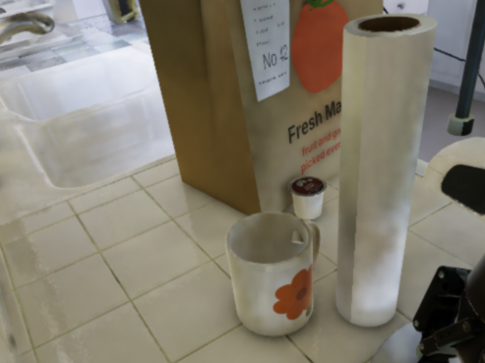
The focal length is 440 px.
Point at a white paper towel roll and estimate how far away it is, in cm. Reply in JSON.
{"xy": [395, 112], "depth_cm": 30.8}
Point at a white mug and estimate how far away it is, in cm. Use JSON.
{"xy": [260, 284], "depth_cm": 40.5}
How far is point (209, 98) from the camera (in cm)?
58.5
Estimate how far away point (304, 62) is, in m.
0.555
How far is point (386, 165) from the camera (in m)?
0.333
